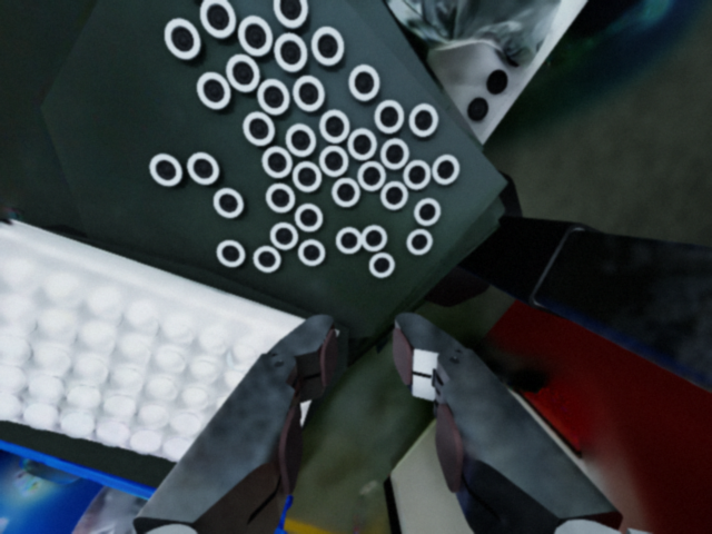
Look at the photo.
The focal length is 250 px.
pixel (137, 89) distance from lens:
21.0 cm
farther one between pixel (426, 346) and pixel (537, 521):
pixel (426, 346)
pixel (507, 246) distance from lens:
46.7 cm
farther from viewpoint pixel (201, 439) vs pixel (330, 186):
pixel (330, 186)
